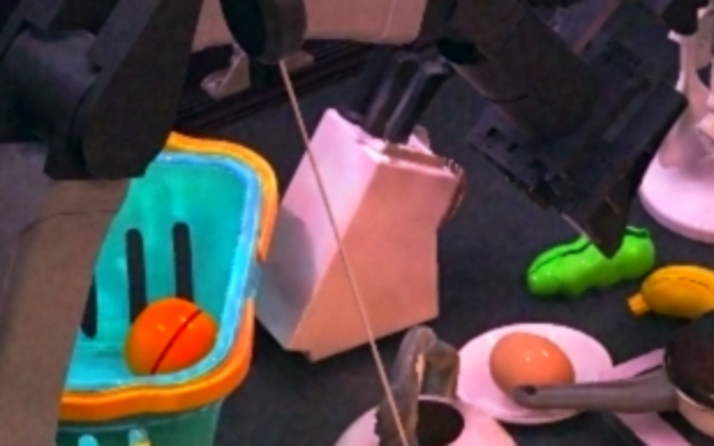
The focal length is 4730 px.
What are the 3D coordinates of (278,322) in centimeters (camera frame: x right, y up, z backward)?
(-4.9, -6.2, -293.5)

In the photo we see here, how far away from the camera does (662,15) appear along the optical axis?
9.072 ft

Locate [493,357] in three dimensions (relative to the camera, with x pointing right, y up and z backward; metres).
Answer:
(0.083, -0.082, -2.878)

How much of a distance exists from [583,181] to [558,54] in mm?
86

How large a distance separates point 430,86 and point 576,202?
13.5cm

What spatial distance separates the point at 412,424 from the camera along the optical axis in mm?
2719

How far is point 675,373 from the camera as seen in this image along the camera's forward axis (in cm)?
279.2

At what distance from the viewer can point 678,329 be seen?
283.6 cm

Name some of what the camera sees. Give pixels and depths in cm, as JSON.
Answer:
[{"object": "lidded frying pan", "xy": [652, 389], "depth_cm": 279.6}]

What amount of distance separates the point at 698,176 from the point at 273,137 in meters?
0.295

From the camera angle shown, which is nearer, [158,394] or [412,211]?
[158,394]

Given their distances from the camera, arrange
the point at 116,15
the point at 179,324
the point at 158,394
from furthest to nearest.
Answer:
the point at 179,324, the point at 158,394, the point at 116,15

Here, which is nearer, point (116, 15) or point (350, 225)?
point (116, 15)

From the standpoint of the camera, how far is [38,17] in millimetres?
2543

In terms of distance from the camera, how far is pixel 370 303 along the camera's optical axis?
2.938m

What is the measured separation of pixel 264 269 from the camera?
295.6cm

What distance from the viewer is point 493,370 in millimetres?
2877

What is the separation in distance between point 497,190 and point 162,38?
0.619m
